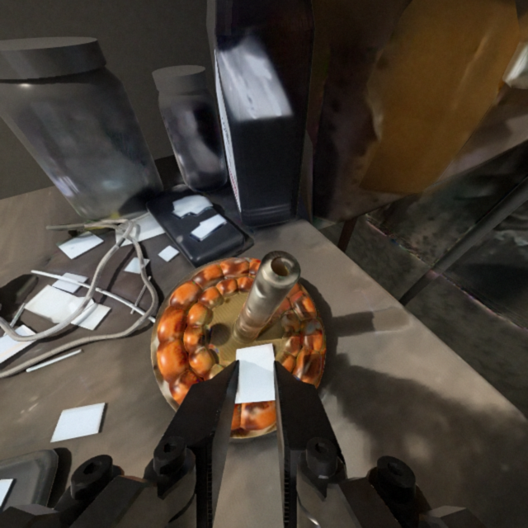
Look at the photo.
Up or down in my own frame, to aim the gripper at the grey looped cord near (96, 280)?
up

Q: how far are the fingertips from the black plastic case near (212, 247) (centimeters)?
approx. 15.5 centimeters

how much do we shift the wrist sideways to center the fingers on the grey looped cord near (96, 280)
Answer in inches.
6.5 inches left

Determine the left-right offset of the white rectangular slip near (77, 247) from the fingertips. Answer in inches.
8.8 inches left

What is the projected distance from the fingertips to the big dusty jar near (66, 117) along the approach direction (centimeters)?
approx. 9.5 centimeters

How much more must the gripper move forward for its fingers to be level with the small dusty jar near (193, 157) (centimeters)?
approx. 18.7 centimeters

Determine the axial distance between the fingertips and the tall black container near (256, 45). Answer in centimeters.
approx. 4.9 centimeters

